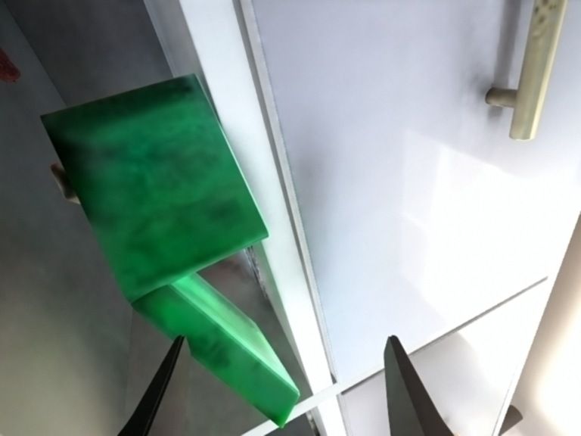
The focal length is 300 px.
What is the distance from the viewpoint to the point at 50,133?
4.55 inches

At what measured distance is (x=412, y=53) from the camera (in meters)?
0.148

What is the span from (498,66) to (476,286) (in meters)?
0.188

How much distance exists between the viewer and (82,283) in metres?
0.308

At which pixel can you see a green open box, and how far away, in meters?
(128, 149), 0.122 meters

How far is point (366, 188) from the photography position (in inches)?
6.93

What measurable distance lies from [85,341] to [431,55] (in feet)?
1.119

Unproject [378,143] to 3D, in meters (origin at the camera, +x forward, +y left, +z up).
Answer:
(0.165, -0.048, 0.040)

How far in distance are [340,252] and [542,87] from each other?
135 mm

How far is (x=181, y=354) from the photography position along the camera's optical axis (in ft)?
0.341

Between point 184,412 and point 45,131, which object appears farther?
point 45,131

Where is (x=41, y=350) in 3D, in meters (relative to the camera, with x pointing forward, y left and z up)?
(0.218, 0.178, -0.094)

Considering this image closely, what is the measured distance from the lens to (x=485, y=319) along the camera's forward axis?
12.51 inches

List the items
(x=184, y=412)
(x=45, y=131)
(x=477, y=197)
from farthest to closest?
(x=45, y=131), (x=477, y=197), (x=184, y=412)

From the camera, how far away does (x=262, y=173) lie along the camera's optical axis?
0.152 metres

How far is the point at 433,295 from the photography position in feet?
0.839

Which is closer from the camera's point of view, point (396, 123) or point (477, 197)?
point (396, 123)

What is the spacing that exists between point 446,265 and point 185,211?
0.685 feet
